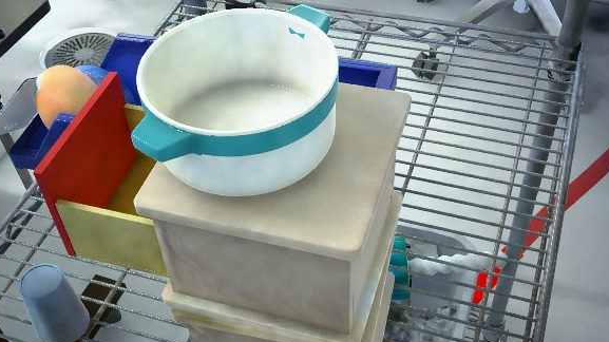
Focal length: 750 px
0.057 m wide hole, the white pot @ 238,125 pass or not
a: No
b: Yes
a
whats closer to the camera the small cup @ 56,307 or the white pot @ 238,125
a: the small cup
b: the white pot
b
